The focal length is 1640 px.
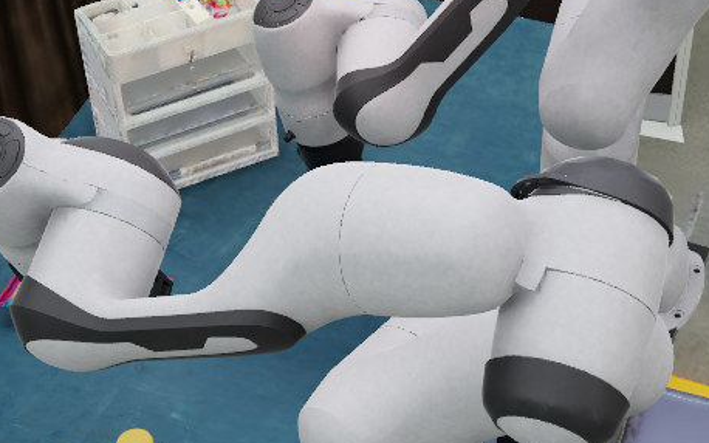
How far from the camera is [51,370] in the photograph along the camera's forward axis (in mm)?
1949

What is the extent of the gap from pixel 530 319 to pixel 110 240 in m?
0.347

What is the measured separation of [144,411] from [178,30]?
0.490 m

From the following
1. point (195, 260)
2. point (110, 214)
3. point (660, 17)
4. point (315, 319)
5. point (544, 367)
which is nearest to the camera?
point (544, 367)

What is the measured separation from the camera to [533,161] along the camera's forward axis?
218.6cm

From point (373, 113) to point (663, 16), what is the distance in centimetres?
31.8

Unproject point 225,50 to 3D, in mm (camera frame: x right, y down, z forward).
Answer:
(-162, -214, 2052)

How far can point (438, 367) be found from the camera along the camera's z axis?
4.438ft

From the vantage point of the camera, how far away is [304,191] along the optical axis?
1176mm

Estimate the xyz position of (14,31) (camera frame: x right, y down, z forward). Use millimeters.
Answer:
(-562, -314, 2708)

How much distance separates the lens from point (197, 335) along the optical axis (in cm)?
120.7

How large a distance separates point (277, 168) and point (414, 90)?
609 mm

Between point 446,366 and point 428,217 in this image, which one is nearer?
point 428,217

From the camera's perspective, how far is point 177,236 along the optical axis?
2.104m

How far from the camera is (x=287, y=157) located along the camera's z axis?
220.6cm

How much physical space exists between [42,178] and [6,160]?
0.031 metres

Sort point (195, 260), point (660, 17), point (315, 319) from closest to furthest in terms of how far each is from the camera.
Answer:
point (315, 319), point (660, 17), point (195, 260)

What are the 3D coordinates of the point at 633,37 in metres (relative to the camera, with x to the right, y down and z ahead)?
(0.288, -0.189, 1.686)

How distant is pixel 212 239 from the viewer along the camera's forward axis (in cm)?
209.9

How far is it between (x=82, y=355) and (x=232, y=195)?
89.8cm

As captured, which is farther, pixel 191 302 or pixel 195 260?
pixel 195 260

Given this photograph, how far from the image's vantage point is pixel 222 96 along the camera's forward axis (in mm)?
2098

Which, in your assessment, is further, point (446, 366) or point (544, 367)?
point (446, 366)
